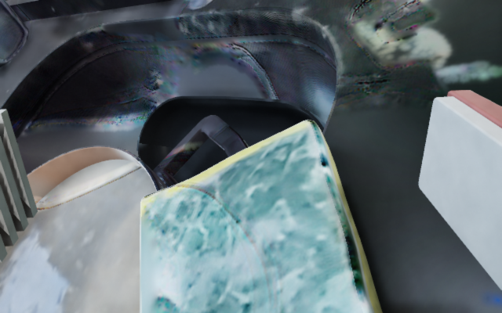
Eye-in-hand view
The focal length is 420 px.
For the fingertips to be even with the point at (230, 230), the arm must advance 0.051 m.
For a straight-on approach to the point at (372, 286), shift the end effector 0.044 m right and 0.062 m down.
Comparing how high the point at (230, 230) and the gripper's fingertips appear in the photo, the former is lower.
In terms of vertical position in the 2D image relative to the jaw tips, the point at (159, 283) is further down.
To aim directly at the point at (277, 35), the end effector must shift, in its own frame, down.
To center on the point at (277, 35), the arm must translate right.
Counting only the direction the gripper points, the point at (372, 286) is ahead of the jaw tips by 0.029 m.
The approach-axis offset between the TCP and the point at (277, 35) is 0.207 m.
